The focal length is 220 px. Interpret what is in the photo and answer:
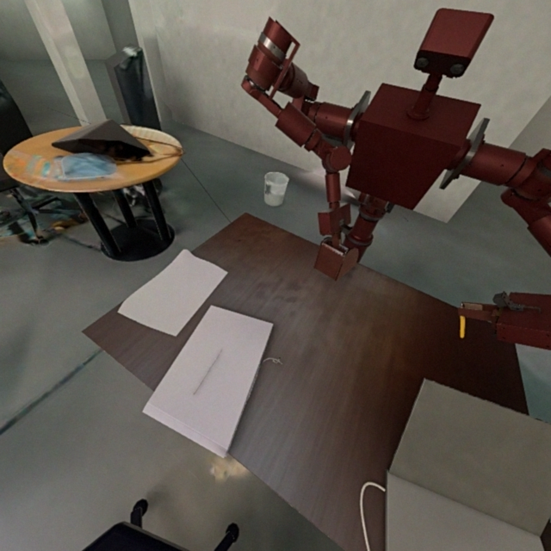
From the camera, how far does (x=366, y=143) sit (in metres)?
0.73

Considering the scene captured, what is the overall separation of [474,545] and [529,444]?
228 millimetres

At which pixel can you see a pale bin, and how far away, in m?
(274, 188), 2.411 m

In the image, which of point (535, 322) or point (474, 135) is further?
point (474, 135)

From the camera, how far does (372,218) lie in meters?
1.03

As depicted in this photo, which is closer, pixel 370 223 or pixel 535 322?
pixel 535 322

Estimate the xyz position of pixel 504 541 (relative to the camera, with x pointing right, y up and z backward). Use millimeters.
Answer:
(464, -539, -452)

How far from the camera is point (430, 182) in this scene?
733 mm

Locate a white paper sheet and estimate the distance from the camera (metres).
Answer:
[170,301], 0.744 metres

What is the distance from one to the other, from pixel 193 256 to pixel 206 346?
39.7 centimetres

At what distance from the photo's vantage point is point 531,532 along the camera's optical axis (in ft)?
1.52

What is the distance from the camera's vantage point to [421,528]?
45.1cm

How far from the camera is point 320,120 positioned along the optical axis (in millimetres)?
781

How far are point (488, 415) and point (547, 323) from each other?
8.37 inches

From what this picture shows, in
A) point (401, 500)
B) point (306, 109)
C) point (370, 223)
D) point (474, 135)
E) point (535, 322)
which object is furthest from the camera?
point (370, 223)

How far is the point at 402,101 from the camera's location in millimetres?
666

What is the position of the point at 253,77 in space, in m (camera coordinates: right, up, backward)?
(-0.052, 0.473, -0.531)

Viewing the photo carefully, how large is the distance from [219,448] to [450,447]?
0.49m

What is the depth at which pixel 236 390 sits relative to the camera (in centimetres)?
56.6
